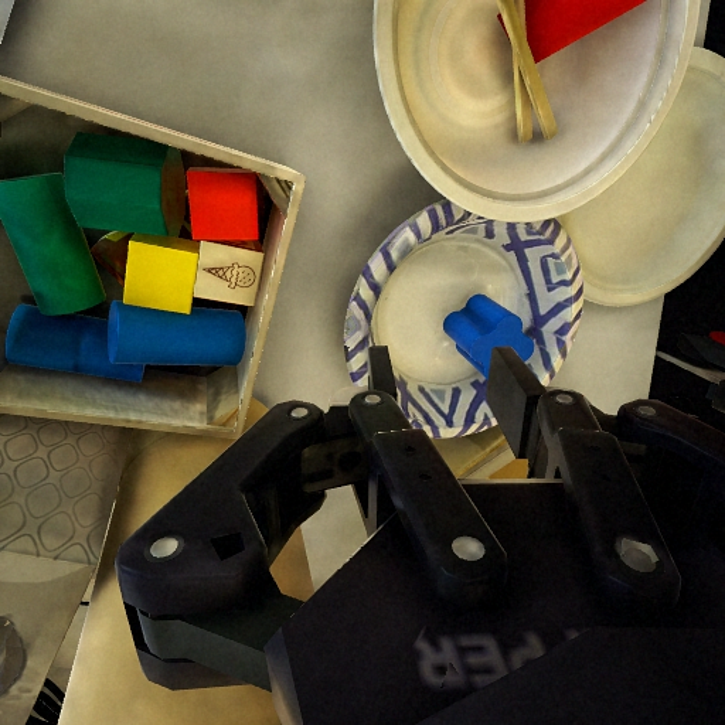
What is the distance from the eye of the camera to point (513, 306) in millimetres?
328

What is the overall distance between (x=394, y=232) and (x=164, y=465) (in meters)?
0.159

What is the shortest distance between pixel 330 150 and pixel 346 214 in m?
0.034

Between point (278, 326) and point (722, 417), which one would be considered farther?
point (722, 417)

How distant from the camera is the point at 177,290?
0.750ft

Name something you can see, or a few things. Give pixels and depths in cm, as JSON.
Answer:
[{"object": "yellow cube", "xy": [174, 259], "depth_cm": 22.3}, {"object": "blue cylinder", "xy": [143, 346], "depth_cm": 22.4}, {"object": "green cylinder", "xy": [50, 273], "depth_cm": 22.1}, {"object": "eight sided green block", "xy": [140, 200], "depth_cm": 20.4}, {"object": "blue block", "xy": [479, 315], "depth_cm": 30.3}, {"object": "red cube", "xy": [221, 203], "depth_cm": 21.8}]

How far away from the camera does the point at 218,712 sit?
0.132m

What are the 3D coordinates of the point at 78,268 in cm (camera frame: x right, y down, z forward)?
(-13.0, -4.3, 22.8)

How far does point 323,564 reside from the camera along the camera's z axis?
1.262ft

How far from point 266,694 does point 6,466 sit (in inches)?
5.42

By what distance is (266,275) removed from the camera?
0.234m

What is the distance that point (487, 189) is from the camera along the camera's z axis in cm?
24.2

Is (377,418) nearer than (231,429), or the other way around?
(377,418)

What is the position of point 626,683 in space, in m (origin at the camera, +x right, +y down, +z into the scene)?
(0.020, 0.025, 0.038)

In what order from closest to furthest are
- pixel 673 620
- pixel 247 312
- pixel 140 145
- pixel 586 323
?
1. pixel 673 620
2. pixel 140 145
3. pixel 247 312
4. pixel 586 323

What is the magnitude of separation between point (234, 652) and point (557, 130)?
290 millimetres

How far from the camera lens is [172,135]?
188mm

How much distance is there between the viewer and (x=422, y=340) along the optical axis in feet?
1.062
